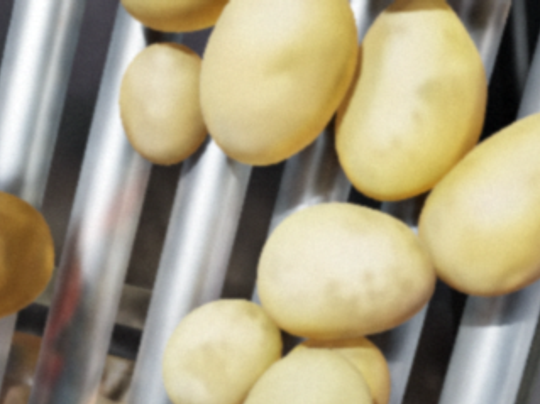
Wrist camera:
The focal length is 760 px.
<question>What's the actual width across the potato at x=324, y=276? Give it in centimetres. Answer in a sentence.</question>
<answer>It measures about 4.6 cm.</answer>
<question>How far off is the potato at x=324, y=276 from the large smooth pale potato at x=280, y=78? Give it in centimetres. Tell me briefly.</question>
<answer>Approximately 4.9 cm.</answer>
